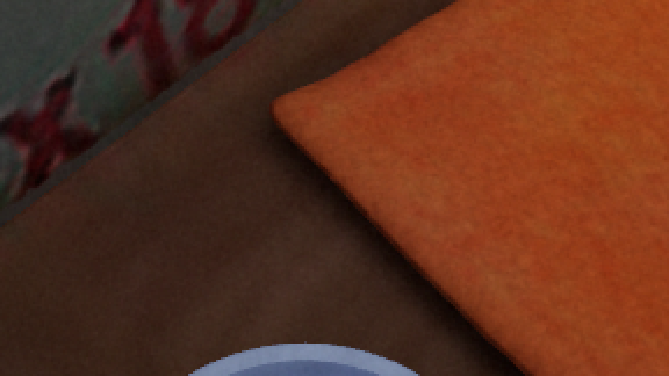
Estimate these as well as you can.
the point at (117, 107) distance from lens: 20.4 cm
the point at (252, 112) vs the point at (521, 244) nearer: the point at (521, 244)
depth at the point at (87, 330): 18.0 cm
depth of the point at (135, 316): 18.2 cm
range the point at (156, 307) to the point at (521, 244): 6.8 cm
